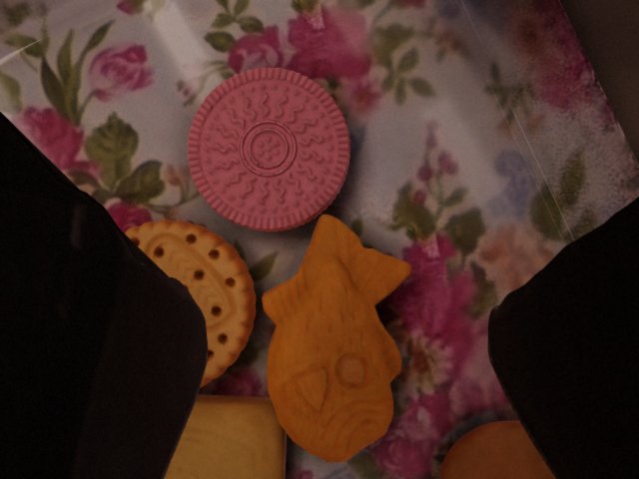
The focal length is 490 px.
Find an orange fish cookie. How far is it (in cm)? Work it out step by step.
Location: (338, 338)
Endpoints: (319, 456), (342, 222)
Size in the image = sqrt((342 - 319)^2 + (456 - 222)^2) = 235 px
Real size: about 6.1 cm
Depth = focal length * real size / size in the image = 490 * 6.1 / 235 = 12.7 cm
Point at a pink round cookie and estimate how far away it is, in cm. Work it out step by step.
Location: (263, 128)
Endpoints: (189, 129), (347, 168)
Size in the image = sqrt((347 - 189)^2 + (168 - 129)^2) = 163 px
Real size: about 4.5 cm
Depth = focal length * real size / size in the image = 490 * 4.5 / 163 = 13.5 cm
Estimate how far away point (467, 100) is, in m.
0.145
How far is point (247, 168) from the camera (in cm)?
13.7
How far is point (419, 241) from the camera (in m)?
0.144
